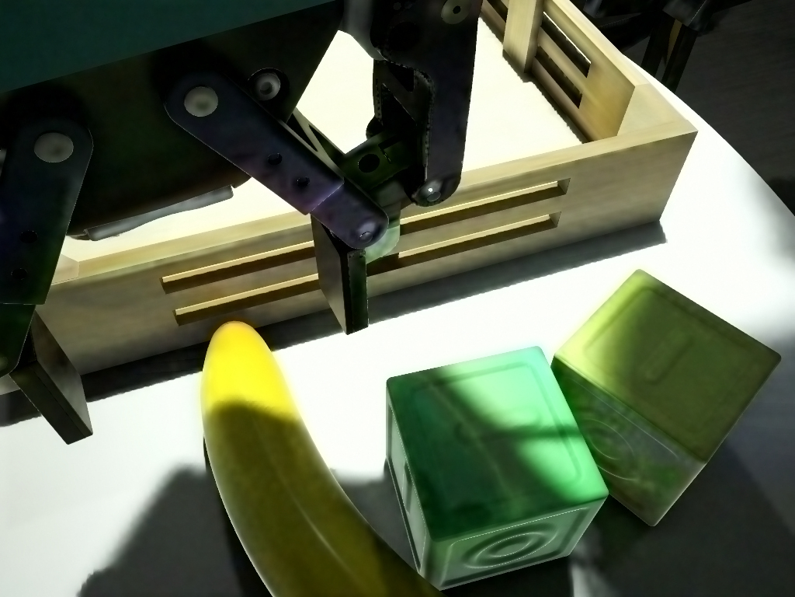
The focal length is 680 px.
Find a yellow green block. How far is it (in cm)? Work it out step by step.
Location: (678, 367)
Edge pixels: (576, 330), (720, 444)
Size in pixels = sqrt((720 - 576)^2 + (444 - 330)^2) = 184 px
Real size: about 5.5 cm
Depth = focal length * real size / size in pixels = 680 * 5.5 / 184 = 20.3 cm
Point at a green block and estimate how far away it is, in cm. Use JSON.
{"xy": [494, 431], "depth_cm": 20.5}
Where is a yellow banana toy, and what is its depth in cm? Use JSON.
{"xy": [279, 463], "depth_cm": 21.3}
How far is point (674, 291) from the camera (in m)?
0.239
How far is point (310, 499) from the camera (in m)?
0.206
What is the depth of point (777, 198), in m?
0.349
